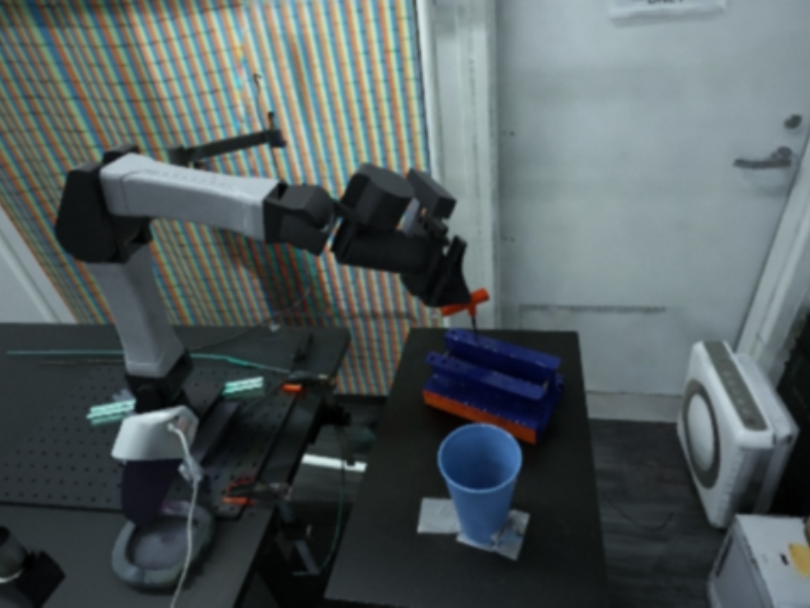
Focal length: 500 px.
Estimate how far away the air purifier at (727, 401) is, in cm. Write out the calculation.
True span ≈ 53.3 cm
Opposite edges: (706, 341), (766, 510)
Span in pixels = √((766 − 706)² + (510 − 341)²) = 179 px
Depth = focal length × true span ÷ span in pixels = 500 × 53.3 ÷ 179 = 148.9 cm
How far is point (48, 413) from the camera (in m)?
0.938
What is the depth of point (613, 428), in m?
1.931
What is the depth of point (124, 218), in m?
0.605
